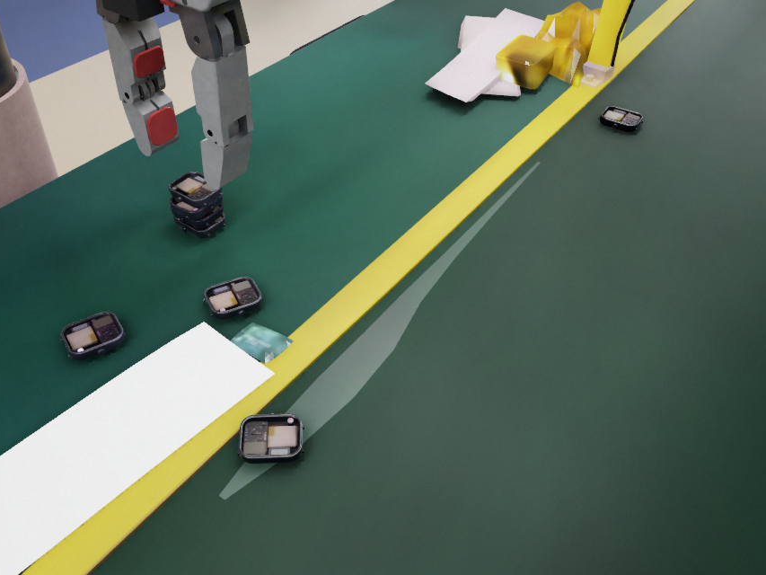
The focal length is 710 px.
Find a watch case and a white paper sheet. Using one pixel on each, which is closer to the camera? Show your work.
Watch case: pixel (620, 121), depth ~ 84.5 cm
White paper sheet: pixel (131, 416), depth ~ 51.8 cm
Comparison: 51.8 < 84.5
Closer to the camera: white paper sheet
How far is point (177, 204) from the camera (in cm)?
66.6
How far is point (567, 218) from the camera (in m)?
0.713
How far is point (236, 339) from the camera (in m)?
0.579
